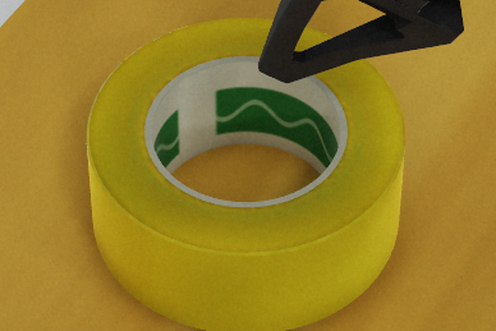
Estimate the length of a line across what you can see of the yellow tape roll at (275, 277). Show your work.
Physical size ≈ 12.5 cm
Opposite edges: (89, 174), (402, 174)
Size in pixels = 402 - 89 = 313 px
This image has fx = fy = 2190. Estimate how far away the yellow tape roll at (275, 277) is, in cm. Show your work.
Depth = focal length × physical size / size in pixels = 2190 × 12.5 / 313 = 87.5 cm
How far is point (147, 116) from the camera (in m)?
0.894
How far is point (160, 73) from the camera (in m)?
0.911
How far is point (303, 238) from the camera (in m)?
0.851
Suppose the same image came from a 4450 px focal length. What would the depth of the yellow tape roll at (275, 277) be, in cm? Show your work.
Depth = focal length × physical size / size in pixels = 4450 × 12.5 / 313 = 177.7 cm
